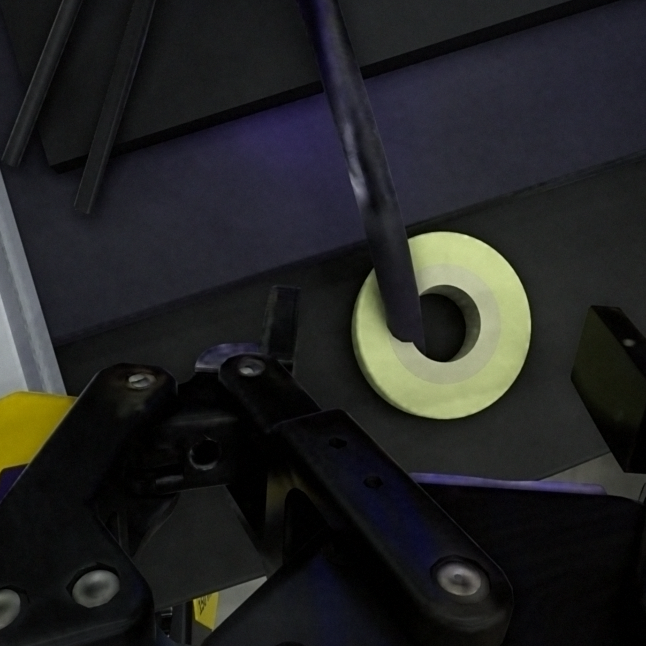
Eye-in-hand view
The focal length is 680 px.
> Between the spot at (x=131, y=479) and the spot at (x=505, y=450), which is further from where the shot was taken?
spot at (x=505, y=450)
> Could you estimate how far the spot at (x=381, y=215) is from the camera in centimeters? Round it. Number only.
16
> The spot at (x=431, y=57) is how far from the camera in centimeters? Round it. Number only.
19
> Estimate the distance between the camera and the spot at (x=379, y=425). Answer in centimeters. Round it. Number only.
19
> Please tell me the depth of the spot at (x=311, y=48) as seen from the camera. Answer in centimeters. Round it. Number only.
16
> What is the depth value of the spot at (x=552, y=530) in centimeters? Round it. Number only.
9
